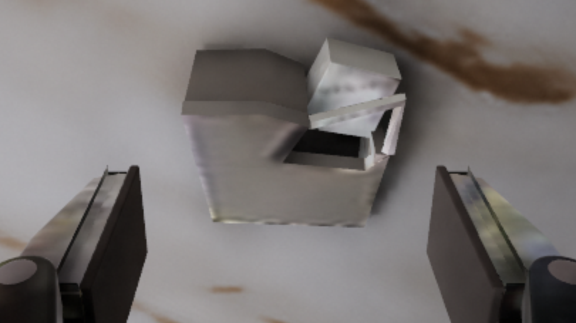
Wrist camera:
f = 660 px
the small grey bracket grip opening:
2.0 inches
